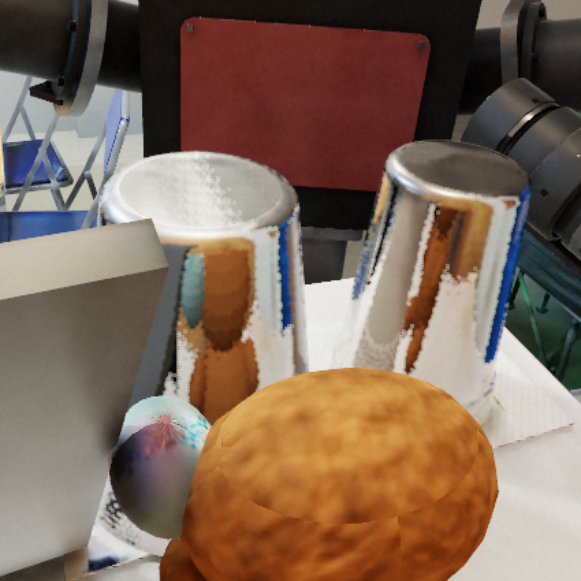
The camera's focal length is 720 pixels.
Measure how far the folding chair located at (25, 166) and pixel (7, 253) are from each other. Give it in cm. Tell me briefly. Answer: Close to 226.2 cm.
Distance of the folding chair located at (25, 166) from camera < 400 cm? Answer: yes
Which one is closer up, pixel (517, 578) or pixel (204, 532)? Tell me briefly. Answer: pixel (204, 532)
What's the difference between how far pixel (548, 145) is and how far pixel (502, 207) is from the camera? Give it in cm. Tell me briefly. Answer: I'd say 22.7 cm.
